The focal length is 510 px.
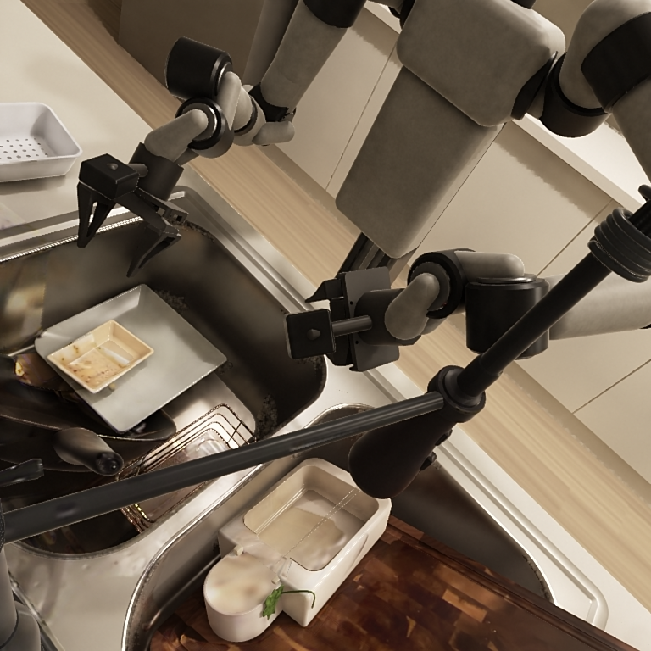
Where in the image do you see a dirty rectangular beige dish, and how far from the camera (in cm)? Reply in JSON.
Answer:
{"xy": [91, 371], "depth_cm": 69.3}

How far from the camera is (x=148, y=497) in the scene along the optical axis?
211 mm

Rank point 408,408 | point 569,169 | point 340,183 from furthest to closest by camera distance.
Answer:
point 340,183 → point 569,169 → point 408,408

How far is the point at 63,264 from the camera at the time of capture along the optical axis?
0.68m

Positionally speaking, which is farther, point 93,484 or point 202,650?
point 93,484

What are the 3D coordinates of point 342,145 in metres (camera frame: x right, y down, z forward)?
(0.075, -0.819, 2.314)

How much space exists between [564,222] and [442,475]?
151.1 centimetres

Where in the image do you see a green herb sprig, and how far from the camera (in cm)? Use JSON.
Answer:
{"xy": [269, 604], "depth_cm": 53.3}

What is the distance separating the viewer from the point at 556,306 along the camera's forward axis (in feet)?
0.82

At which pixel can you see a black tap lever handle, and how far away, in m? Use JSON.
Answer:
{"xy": [11, 474], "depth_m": 0.371}

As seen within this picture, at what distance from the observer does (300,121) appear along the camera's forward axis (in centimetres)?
240.4

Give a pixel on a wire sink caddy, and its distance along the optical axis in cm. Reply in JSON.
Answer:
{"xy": [211, 442], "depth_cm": 66.0}

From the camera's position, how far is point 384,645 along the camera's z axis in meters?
0.53

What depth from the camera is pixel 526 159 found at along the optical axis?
1852 millimetres

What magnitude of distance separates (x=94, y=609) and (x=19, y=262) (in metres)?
0.41

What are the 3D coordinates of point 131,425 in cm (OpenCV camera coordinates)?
(-25.3, 13.0, 66.4)

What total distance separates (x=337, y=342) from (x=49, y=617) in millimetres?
340

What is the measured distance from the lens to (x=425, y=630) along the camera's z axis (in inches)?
21.54

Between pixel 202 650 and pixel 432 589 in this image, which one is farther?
pixel 432 589

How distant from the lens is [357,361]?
1.676ft

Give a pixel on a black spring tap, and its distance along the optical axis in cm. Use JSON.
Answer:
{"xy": [390, 465], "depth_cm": 35.4}
